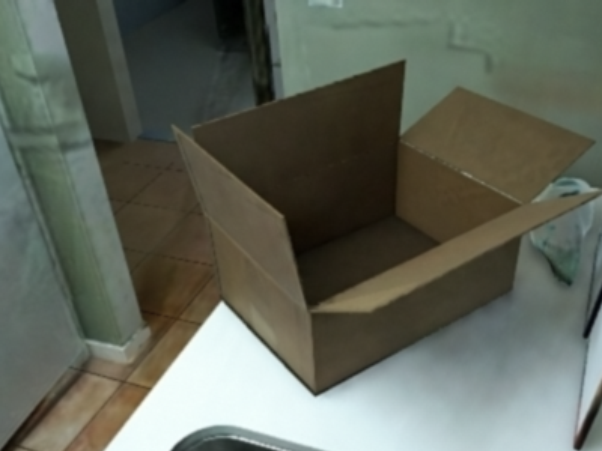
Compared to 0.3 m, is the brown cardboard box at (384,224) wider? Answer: yep
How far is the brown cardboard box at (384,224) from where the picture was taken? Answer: around 1.37 m
